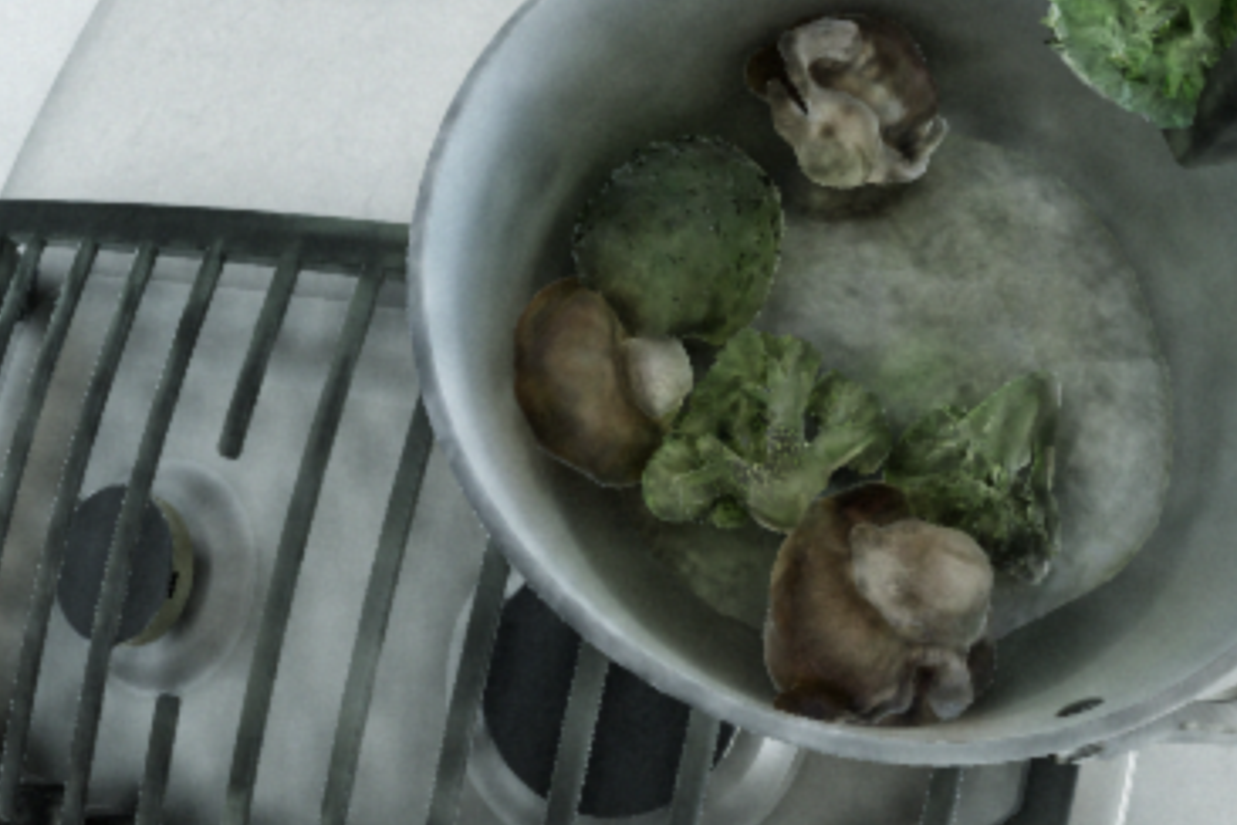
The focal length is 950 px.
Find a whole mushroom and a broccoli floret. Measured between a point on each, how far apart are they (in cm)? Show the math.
Whole mushroom: at (572, 336), depth ≈ 22.4 cm
Broccoli floret: at (704, 481), depth ≈ 22.4 cm
Gap across the image ≈ 4.8 cm
Depth gap = 22.4 - 22.4 = 0.0 cm
Distance = sqrt(gap across the image^2 + depth gap^2) = sqrt(4.8^2 + 0.0^2) = 4.8 cm
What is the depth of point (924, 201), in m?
0.272
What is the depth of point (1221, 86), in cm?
10.5
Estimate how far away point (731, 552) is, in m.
0.263
